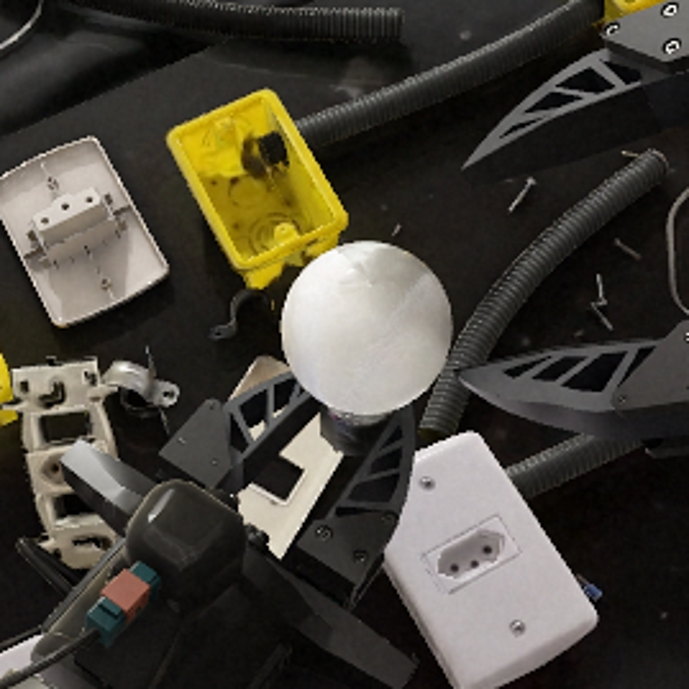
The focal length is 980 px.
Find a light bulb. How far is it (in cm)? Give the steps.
Location: (385, 347)
Edges: (308, 391), (425, 265)
Size in the image = √((425 - 308)² + (391 - 265)²) = 172 px
True size ≈ 5.7 cm
Depth = focal length × true size / size in the image = 980 × 5.7 / 172 = 32.5 cm
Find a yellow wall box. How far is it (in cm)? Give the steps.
Location: (293, 213)
Edges: (205, 215), (312, 159)
Size in the image = √((312 - 205)² + (215 - 159)²) = 121 px
True size ≈ 7.1 cm
Depth = focal length × true size / size in the image = 980 × 7.1 / 121 = 57.5 cm
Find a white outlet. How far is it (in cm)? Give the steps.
Location: (467, 528)
Edges: (405, 606), (537, 521)
Size in the image = √((537 - 405)² + (606 - 521)²) = 157 px
True size ≈ 7.7 cm
Depth = focal length × true size / size in the image = 980 × 7.7 / 157 = 48.1 cm
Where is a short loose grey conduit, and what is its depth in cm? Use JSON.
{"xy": [610, 195], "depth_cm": 57.8}
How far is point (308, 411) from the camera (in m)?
0.40
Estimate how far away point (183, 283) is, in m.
0.60
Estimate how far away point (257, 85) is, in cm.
64.9
